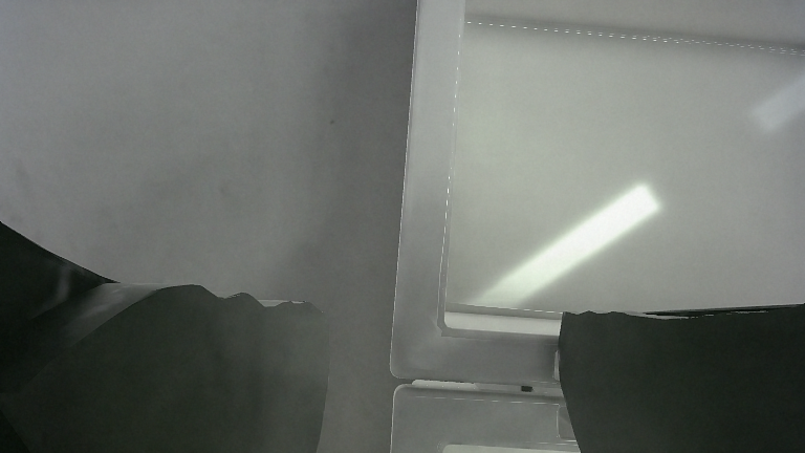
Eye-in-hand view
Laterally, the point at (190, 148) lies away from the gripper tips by 8 centimetres left.
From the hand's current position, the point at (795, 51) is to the right.
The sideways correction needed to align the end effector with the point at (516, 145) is 3 centimetres right.
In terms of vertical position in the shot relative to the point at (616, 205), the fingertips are further down.
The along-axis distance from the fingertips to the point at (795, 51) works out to 12 centimetres.
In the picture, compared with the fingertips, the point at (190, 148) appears higher.
